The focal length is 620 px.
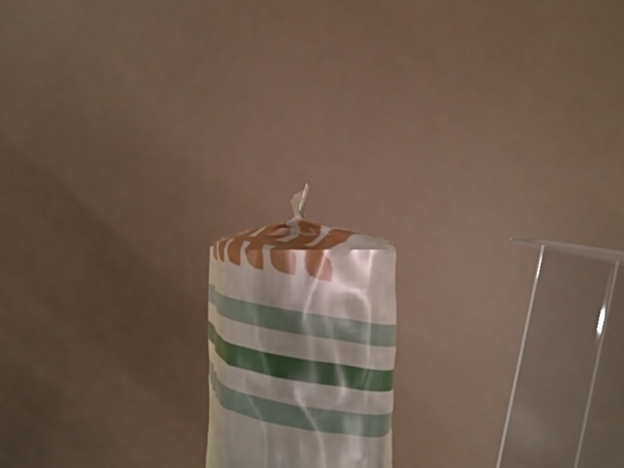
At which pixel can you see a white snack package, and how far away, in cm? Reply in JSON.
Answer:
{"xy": [305, 425], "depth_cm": 12.0}

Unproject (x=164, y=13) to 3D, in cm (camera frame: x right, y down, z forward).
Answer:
(-10.5, -15.7, 45.1)

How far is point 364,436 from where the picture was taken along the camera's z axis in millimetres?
123

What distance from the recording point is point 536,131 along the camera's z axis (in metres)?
0.446

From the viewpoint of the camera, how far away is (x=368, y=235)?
12.8 cm

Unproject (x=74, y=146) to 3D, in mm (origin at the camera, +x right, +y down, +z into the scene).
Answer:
(-170, -62, 451)

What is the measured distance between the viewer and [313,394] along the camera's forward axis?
12.1cm

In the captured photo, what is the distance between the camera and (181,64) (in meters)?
0.450

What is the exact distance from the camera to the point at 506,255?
446 mm

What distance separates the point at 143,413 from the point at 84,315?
83 millimetres

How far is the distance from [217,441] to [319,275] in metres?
0.044

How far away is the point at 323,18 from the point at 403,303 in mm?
213

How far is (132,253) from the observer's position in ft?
1.477

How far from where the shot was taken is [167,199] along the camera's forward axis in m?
0.450

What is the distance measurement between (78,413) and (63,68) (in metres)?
0.247
